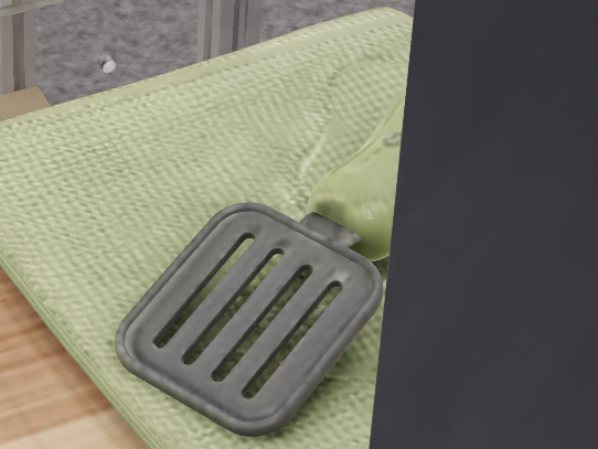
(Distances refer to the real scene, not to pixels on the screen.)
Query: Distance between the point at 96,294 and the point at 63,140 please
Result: Best guess: 4.2 cm.
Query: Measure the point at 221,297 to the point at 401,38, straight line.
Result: Close to 9.1 cm.
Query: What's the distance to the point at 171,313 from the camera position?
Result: I'd say 39.3 cm.
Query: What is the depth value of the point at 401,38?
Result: The depth is 46.4 cm.
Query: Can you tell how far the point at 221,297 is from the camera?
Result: The point at 221,297 sits about 39.4 cm away.
